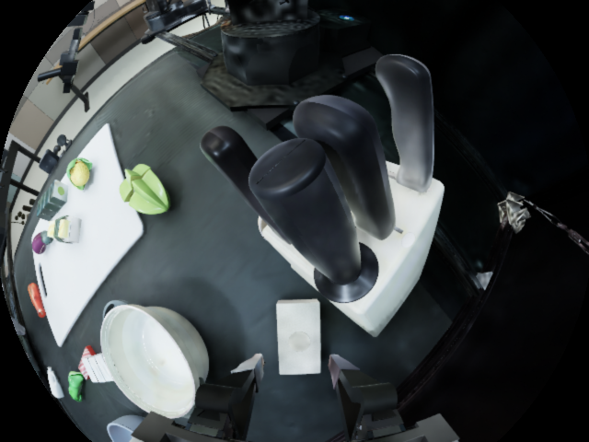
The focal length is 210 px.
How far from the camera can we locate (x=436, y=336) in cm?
17.8

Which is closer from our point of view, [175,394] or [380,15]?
[175,394]

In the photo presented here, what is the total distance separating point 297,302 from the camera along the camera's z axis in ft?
0.570

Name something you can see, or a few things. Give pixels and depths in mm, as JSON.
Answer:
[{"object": "yellow sushi", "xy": [68, 234], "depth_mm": 172}, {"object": "toy knife", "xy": [409, 74], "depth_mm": 43}, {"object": "cream container", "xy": [145, 367], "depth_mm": 156}, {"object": "rectangular block", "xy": [293, 335], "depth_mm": 162}, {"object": "black-handled utensil", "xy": [286, 197], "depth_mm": 31}]

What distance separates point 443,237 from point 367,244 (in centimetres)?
18.3

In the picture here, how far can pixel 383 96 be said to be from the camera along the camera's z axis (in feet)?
0.846

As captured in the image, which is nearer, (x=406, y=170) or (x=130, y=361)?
(x=406, y=170)

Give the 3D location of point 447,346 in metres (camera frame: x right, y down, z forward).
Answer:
(0.174, 0.143, 0.158)

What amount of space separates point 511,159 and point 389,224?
0.315 meters

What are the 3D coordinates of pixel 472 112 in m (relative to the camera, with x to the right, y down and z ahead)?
(0.251, -0.153, 0.185)

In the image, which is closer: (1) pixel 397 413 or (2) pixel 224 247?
(1) pixel 397 413

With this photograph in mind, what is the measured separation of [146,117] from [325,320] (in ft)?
1.285

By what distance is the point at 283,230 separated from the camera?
4.0 centimetres

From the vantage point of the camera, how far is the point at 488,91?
5.45 inches

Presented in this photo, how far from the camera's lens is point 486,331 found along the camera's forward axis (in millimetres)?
138

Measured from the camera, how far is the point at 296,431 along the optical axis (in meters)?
0.152

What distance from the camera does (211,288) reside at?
19.4 centimetres

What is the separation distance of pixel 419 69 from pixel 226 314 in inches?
8.99
